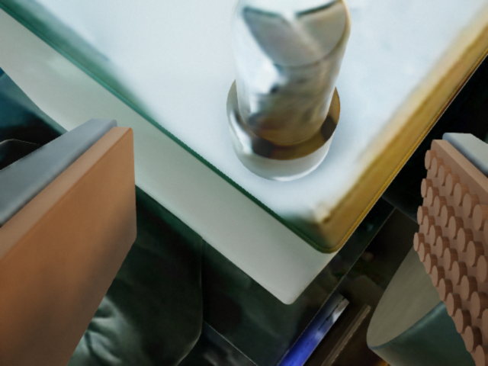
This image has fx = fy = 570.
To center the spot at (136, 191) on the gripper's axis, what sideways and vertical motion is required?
left by 9.3 cm, down by 10.2 cm

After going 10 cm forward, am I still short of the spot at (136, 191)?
yes

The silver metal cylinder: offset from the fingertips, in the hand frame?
left by 0.0 cm, up by 1.8 cm, forward by 0.9 cm

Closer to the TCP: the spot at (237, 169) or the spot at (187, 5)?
the spot at (237, 169)

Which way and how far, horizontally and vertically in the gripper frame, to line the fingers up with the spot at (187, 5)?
left by 2.7 cm, up by 2.7 cm

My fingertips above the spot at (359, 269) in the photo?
yes

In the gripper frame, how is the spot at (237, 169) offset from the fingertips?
left by 1.0 cm, down by 1.6 cm, forward by 5.9 cm

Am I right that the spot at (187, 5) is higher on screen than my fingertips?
yes

